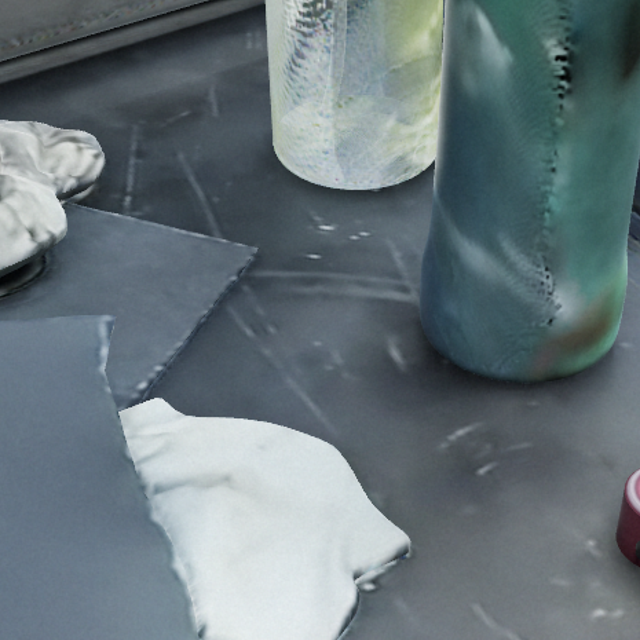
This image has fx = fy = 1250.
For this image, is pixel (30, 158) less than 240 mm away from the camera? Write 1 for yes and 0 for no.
0

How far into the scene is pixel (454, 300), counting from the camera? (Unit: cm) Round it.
I'd say 40 cm.

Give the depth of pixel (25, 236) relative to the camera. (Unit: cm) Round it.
Approximately 45 cm.

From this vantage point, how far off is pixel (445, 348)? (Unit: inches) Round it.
Maybe 16 in.

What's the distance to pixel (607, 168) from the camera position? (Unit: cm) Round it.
Pixel (607, 168) sits about 37 cm away.

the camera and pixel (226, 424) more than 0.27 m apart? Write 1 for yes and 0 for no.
1

